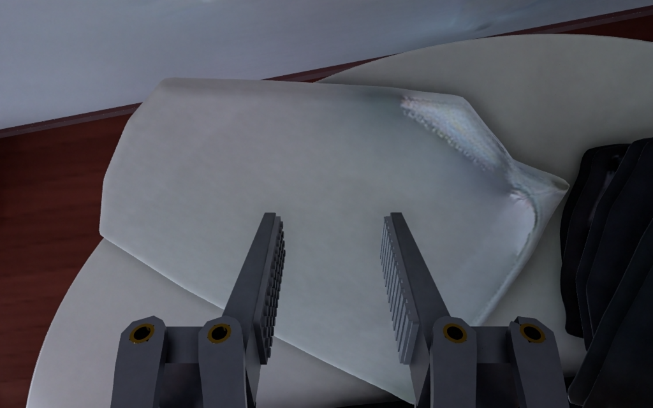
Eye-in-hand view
1. What lateral correction lines the TCP up with pixel (309,189)?
1.3 cm to the left
2. How far are the pincers' tips from pixel (202,255)?
1. 6.8 cm
2. 10.7 cm
3. 4.4 cm
4. 16.7 cm
2
3. How far are the fingers' ends from pixel (229,227)?
1. 8.7 cm
2. 4.5 cm
3. 16.8 cm
1
4. How much more must the gripper move forward for its fingers to be level with pixel (309,189)?
1. 2.0 cm
2. 5.8 cm
3. 3.4 cm
4. 1.1 cm
2
